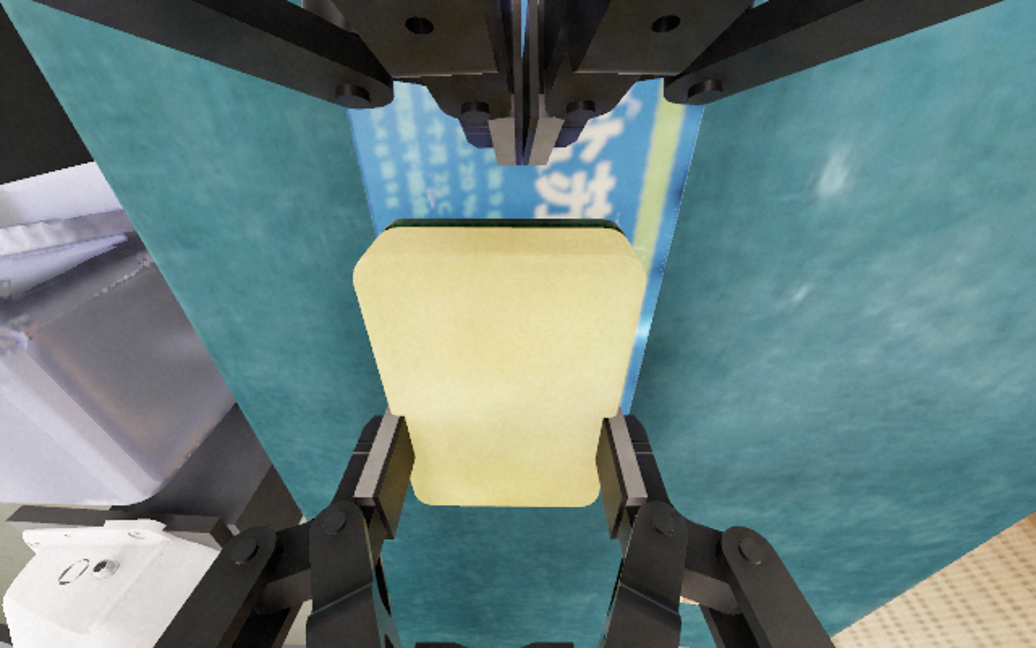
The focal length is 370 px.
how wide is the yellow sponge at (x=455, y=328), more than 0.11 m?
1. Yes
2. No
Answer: 2. No
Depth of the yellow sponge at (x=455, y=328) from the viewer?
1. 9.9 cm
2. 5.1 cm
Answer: 1. 9.9 cm
